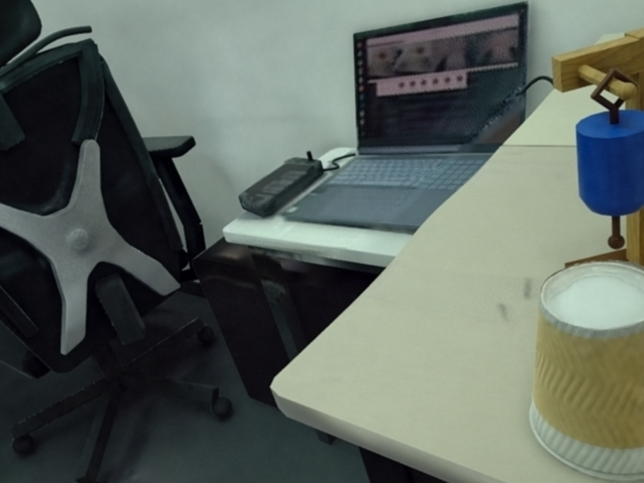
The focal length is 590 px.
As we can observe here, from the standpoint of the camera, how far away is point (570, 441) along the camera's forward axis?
0.925 feet

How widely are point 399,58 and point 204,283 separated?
26.04 inches

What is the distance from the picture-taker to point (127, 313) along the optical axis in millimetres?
1231

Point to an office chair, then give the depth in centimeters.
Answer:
(70, 275), 112.2 centimeters

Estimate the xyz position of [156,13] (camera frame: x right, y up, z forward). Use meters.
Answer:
(-0.406, 0.560, 1.432)

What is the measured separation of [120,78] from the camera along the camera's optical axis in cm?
166.4

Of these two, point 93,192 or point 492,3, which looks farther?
point 93,192

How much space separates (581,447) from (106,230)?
1.058m

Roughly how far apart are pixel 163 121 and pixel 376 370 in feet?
4.677

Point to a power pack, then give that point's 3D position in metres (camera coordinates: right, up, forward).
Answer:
(275, 199), at (-0.086, 0.078, 1.076)

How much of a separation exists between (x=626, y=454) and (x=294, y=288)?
900 millimetres

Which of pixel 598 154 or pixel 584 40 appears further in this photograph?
pixel 584 40

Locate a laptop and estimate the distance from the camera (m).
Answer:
(448, 109), 1.033 m

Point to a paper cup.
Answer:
(596, 399)

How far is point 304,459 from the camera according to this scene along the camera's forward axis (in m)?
1.324

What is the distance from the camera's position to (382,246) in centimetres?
88.6

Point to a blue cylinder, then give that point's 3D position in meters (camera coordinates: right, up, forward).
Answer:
(599, 137), at (0.137, 0.051, 0.290)

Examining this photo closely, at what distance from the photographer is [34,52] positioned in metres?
1.052

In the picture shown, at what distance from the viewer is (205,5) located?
1.323m

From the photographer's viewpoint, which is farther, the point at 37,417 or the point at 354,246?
the point at 37,417

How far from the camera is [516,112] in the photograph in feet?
3.145

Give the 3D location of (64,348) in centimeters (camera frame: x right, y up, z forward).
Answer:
(-50.2, -20.9, 113.2)
